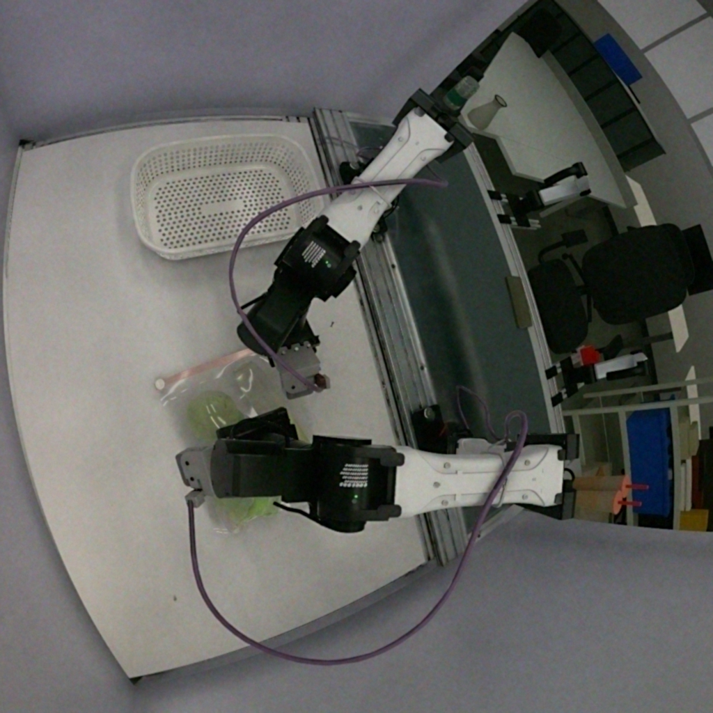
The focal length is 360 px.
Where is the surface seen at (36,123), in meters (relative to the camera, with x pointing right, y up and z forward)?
(-0.706, 0.514, 0.435)

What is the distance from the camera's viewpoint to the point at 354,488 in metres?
0.282

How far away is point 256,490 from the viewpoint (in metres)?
0.281

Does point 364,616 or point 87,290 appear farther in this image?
point 364,616

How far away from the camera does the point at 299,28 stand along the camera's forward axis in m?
0.509

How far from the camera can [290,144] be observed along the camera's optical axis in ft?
2.097

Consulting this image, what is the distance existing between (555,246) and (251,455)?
1808 mm

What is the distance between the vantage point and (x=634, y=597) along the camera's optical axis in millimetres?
385

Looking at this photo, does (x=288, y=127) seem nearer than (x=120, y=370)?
No

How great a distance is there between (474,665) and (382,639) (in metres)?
0.197

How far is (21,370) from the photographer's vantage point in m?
0.426

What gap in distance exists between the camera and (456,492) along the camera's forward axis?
11.49 inches

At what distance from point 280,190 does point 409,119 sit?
0.434 m

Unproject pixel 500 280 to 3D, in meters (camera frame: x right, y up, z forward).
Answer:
(0.420, 0.221, 0.969)

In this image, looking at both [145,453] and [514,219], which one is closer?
[145,453]

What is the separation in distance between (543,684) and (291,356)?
2.058 feet

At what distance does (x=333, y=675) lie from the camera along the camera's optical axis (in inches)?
17.77
